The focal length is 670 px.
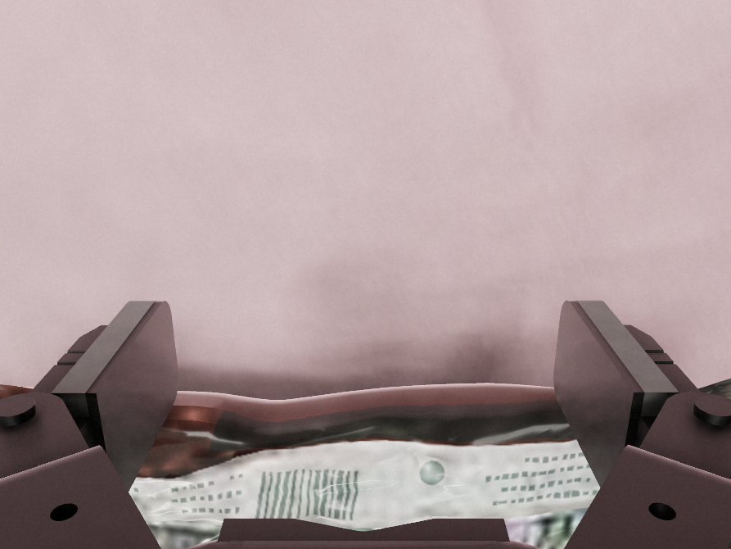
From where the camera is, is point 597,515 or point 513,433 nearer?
point 597,515

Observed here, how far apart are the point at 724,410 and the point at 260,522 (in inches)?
2.40

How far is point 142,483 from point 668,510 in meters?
0.132

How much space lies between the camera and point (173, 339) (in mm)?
134

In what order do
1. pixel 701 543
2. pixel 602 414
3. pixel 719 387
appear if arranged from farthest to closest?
pixel 719 387
pixel 602 414
pixel 701 543

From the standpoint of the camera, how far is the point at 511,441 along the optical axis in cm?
16.0

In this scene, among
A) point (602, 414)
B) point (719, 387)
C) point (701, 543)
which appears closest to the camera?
point (701, 543)

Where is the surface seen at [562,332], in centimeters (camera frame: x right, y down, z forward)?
(3.9, 1.1, 13.1)

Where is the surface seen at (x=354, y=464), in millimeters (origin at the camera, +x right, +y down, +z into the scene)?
(-3, 46, 163)

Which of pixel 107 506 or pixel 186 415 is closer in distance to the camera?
pixel 107 506

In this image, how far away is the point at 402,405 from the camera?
167 mm

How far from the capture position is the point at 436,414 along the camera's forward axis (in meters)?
0.164

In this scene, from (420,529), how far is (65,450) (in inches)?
1.75

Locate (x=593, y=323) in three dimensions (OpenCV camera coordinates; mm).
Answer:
(41, 9, 118)

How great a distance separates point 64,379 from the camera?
100 mm

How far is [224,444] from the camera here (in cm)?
16.4

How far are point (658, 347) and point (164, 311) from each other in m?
0.091

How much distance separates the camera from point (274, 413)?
171mm

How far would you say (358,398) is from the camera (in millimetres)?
172

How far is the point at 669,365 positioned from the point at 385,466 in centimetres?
7.5

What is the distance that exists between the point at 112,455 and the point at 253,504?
0.069 metres

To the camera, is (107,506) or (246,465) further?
(246,465)

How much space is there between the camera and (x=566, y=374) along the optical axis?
0.424 ft
